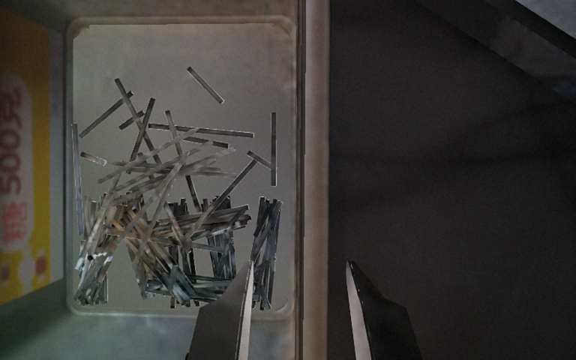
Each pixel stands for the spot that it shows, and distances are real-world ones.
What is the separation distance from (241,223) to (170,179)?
0.145 ft

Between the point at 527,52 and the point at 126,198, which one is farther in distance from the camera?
the point at 126,198

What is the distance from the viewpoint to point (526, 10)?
0.20 meters

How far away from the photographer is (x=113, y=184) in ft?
0.94

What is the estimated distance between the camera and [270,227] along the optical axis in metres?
0.29

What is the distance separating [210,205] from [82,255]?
7.1cm

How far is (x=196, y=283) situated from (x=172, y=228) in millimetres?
33

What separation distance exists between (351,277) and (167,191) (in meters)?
0.14

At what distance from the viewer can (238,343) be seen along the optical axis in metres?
0.13

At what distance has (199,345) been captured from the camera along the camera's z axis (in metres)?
0.13

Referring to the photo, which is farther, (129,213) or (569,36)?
(129,213)

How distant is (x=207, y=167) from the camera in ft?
0.94

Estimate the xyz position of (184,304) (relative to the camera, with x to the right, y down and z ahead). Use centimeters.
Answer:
(-5.6, 6.6, 28.4)

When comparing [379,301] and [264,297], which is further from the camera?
[264,297]

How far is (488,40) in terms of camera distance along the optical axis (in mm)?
236

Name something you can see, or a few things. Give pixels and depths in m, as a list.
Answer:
- grey metal pin [161, 166]: 0.284 m

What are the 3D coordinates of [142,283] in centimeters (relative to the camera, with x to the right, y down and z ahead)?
(-8.0, 5.7, 29.3)

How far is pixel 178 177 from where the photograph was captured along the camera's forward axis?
285 millimetres
